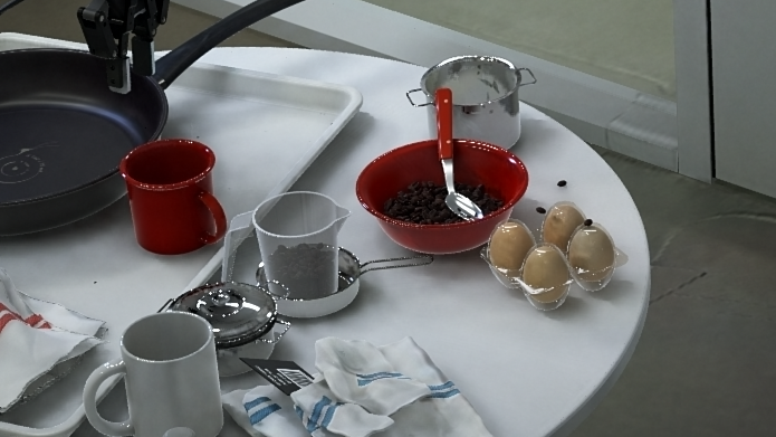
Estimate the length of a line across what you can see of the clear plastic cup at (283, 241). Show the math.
Actual span ≈ 10.4 cm
Edges: (227, 230), (338, 252)
Span in pixels = √((338 − 227)² + (252 − 230)²) = 113 px
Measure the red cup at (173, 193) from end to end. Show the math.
Actual span ≈ 11.5 cm
Edges: (162, 139), (185, 253)
Span in pixels = √((185 − 162)² + (253 − 139)²) = 116 px
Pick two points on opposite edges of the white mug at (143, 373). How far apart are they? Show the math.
Actual span ≈ 11.0 cm
Edges: (91, 373), (218, 373)
Span in pixels = 218 − 91 = 127 px
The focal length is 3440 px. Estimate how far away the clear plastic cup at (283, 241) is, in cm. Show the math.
Depth = focal length × actual span ÷ span in pixels = 3440 × 10.4 ÷ 113 = 316.6 cm
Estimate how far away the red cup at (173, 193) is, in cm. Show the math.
Depth = focal length × actual span ÷ span in pixels = 3440 × 11.5 ÷ 116 = 341.0 cm
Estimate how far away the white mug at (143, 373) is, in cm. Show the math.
Depth = focal length × actual span ÷ span in pixels = 3440 × 11.0 ÷ 127 = 298.0 cm
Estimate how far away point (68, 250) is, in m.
3.29
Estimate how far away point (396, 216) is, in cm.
329.1
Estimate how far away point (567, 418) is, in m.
3.01
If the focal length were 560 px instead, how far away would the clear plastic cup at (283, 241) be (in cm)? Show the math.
Depth = focal length × actual span ÷ span in pixels = 560 × 10.4 ÷ 113 = 51.5 cm
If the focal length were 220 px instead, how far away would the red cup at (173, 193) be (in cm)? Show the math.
Depth = focal length × actual span ÷ span in pixels = 220 × 11.5 ÷ 116 = 21.8 cm
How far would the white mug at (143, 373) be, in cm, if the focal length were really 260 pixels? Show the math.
Depth = focal length × actual span ÷ span in pixels = 260 × 11.0 ÷ 127 = 22.5 cm
